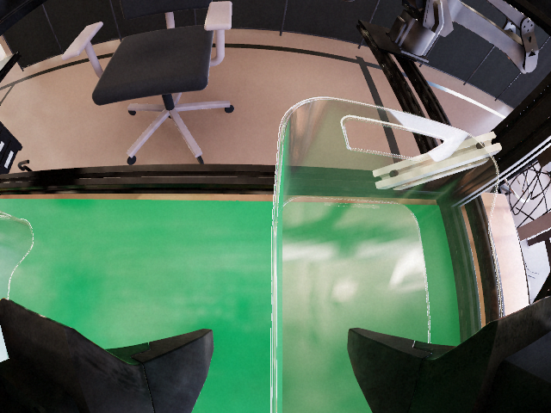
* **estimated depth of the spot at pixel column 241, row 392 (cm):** 14.7
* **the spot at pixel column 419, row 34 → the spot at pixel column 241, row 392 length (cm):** 48.2
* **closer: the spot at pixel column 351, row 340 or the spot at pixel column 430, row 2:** spot at pixel column 351, row 340
